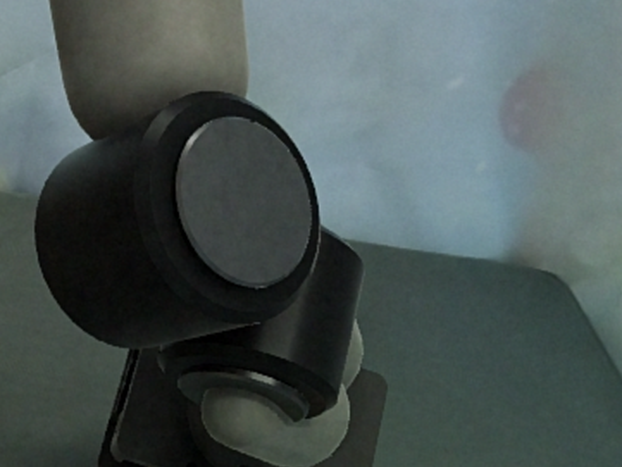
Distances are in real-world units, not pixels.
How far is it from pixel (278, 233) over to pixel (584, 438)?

0.501 metres

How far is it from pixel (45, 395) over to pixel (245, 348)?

0.305 metres

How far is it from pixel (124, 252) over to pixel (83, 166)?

0.034 metres

